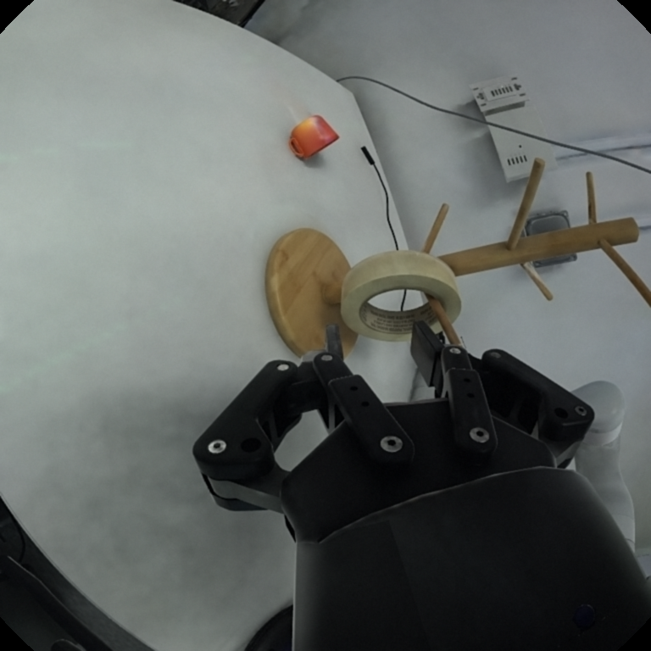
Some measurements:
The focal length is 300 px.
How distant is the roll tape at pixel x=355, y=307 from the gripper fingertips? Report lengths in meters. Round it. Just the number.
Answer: 0.10
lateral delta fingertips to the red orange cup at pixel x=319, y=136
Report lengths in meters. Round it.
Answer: left by 0.03
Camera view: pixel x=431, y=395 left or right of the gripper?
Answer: right
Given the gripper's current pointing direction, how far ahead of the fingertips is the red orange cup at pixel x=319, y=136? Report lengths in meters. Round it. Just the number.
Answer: 0.25
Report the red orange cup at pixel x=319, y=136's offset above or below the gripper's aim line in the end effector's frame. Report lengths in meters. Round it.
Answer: up by 0.17
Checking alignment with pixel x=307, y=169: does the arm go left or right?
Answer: left
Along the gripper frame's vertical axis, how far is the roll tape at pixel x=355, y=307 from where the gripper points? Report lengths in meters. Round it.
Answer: down by 0.02
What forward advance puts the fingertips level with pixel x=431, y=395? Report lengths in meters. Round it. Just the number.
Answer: 0.26
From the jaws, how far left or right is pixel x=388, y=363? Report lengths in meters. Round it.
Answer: right by 0.08
